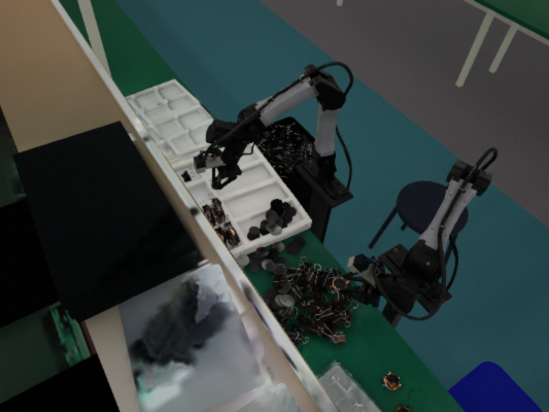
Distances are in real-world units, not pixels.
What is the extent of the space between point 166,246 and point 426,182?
4.851 feet

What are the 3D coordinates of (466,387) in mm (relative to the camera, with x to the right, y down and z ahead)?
(631, 599, 1408)

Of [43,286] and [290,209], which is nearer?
[43,286]

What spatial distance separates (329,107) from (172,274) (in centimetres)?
64.9

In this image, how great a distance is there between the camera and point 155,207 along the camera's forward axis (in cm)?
98.6

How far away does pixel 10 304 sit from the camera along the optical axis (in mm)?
1148

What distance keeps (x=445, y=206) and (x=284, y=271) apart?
508 mm

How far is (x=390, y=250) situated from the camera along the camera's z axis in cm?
135.2

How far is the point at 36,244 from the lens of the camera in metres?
1.27

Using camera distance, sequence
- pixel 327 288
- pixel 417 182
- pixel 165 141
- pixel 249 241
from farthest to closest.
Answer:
pixel 417 182 > pixel 165 141 > pixel 249 241 > pixel 327 288

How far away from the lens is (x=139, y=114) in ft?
5.64

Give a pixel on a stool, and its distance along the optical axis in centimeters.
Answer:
(424, 199), 195.9 centimeters

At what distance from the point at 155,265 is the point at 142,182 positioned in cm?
23.8

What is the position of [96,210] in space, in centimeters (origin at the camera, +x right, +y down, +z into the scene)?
(-40.7, 1.1, 97.4)

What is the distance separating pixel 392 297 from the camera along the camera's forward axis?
3.227ft

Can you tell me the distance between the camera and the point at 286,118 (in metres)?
1.88

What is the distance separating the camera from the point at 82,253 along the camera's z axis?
89.6 cm

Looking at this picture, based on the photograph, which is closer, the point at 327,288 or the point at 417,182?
the point at 327,288
